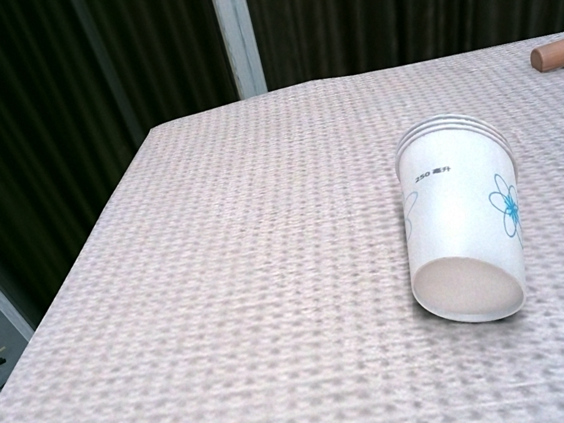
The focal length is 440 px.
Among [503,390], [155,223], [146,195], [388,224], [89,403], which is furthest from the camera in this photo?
[146,195]

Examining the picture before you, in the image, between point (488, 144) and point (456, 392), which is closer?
point (456, 392)

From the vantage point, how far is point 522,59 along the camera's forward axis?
0.457 meters

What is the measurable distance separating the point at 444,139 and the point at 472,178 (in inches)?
1.35

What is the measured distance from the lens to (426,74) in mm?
474

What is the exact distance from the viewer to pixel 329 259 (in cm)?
27.8

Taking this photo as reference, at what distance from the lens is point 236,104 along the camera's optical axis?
510 millimetres

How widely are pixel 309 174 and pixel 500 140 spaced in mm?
153

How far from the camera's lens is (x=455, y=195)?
21.3 centimetres

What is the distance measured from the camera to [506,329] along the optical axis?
213mm

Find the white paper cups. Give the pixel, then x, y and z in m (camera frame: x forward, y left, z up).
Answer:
(480, 284), at (0.204, -0.091, -0.034)

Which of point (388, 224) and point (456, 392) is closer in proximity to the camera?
point (456, 392)

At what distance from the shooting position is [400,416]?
7.48 inches

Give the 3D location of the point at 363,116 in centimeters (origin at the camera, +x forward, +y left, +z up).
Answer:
(42.7, -7.9, 9.1)

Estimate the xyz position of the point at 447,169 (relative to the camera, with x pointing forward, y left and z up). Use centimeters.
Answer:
(22.6, -8.4, 2.1)

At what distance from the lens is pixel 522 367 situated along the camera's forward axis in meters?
0.196

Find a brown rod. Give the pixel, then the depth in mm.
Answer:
[551,59], 416 mm

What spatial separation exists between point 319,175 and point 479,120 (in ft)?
0.445

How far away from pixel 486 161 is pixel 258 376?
0.526 feet
